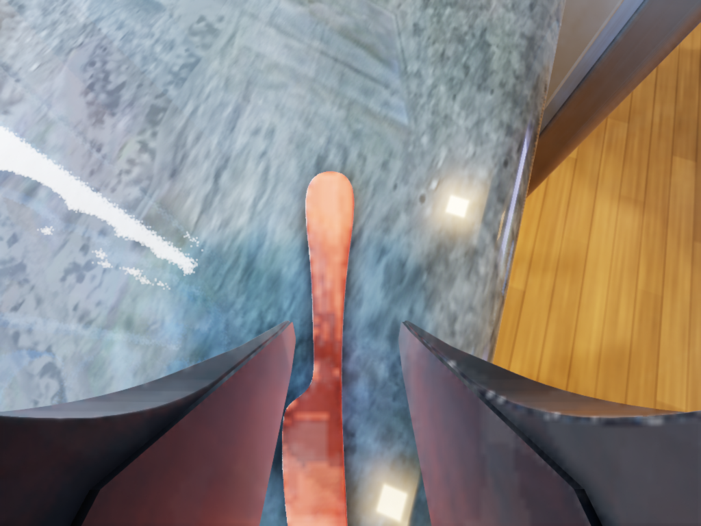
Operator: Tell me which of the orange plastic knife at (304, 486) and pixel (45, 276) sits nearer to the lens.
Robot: the orange plastic knife at (304, 486)
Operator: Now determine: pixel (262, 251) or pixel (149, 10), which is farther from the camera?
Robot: pixel (149, 10)
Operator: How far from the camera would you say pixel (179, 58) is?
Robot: about 0.186m
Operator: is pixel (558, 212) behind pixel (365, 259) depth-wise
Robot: yes
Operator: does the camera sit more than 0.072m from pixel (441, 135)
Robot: yes
